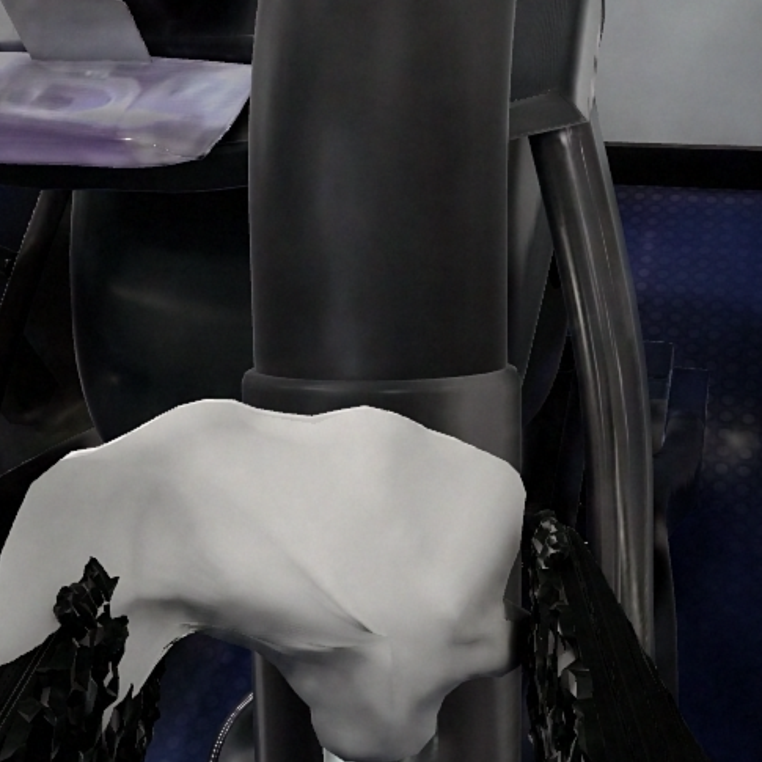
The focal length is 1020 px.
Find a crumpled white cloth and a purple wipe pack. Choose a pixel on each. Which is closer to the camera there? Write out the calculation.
Crumpled white cloth: pixel (424, 561), depth ≈ 9.6 cm
Purple wipe pack: pixel (29, 107), depth ≈ 61.9 cm
Compare the depths: 9.6 < 61.9
Closer: crumpled white cloth
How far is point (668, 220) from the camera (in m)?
1.896
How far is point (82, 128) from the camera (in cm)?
59.6
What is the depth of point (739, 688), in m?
1.351
